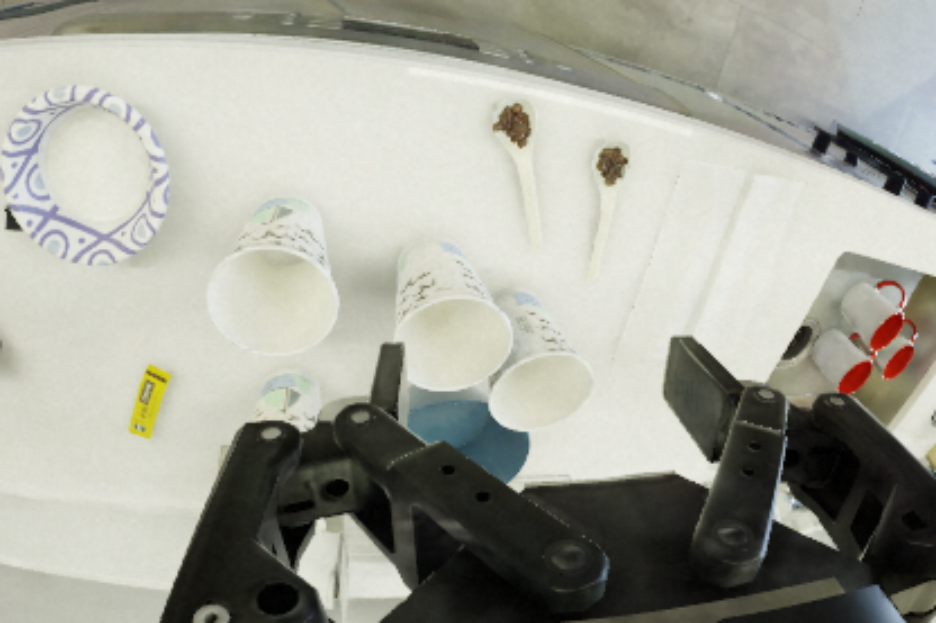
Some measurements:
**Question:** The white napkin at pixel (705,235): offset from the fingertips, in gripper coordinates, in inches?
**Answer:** right by 9.5; down by 1.6; forward by 13.6

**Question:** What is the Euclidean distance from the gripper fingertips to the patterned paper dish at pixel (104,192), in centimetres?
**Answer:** 39.5

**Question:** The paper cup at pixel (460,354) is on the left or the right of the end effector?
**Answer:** left

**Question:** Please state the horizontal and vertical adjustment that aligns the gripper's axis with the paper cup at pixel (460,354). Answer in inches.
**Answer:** left by 0.4; down by 4.7

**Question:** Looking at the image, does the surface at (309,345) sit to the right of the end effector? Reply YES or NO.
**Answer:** NO

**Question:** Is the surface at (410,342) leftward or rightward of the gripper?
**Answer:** left

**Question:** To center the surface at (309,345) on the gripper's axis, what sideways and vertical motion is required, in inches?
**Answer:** left by 4.7; down by 3.3

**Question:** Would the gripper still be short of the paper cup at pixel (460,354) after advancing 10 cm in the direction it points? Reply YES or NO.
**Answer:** YES

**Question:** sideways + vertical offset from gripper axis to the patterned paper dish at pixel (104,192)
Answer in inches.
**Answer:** left by 11.9; up by 1.0

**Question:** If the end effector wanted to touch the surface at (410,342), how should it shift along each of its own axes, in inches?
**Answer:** left by 2.0; down by 4.3; forward by 9.7

